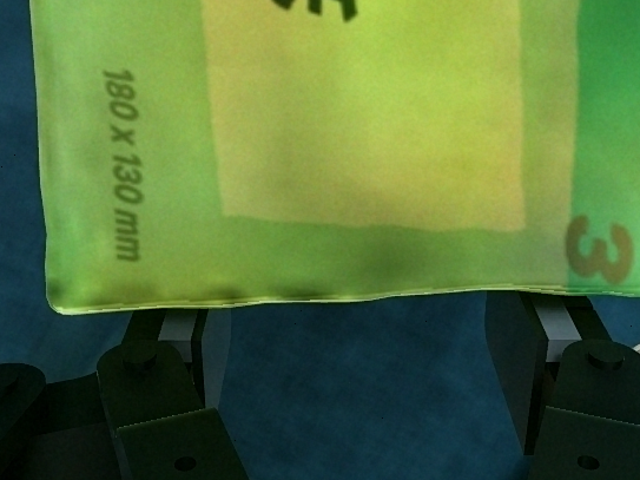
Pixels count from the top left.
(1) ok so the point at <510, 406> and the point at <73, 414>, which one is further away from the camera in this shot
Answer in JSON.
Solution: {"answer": "point at <510, 406>"}
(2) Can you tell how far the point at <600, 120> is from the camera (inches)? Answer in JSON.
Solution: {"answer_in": 5.2}
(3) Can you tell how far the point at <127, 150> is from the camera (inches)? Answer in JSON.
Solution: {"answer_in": 5.1}
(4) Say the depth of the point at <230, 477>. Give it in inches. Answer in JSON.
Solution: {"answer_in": 3.9}
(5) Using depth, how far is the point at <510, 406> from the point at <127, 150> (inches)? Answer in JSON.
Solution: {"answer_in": 3.1}
